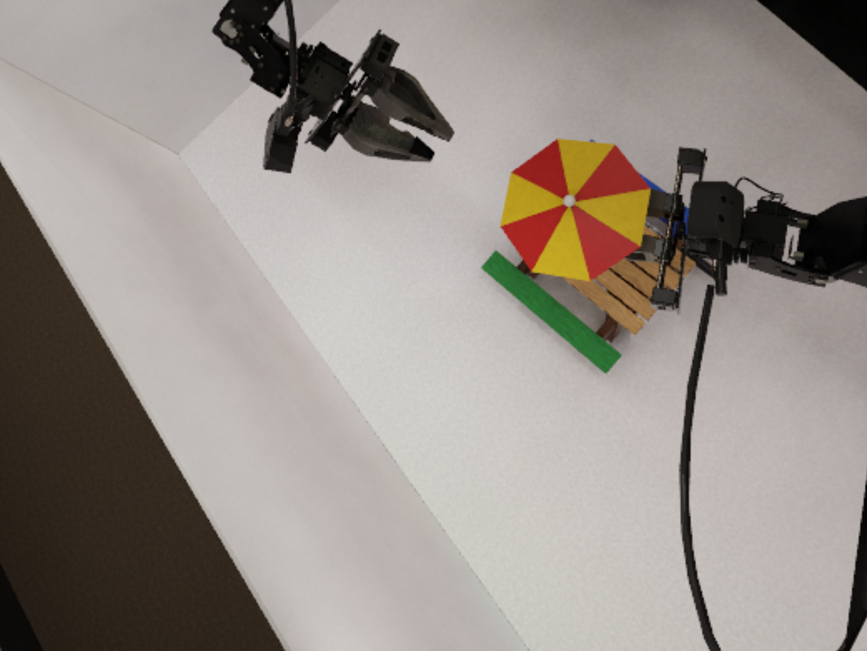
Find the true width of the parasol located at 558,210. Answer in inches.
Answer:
5.1 in
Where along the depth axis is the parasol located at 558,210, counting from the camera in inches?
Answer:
30.0 in
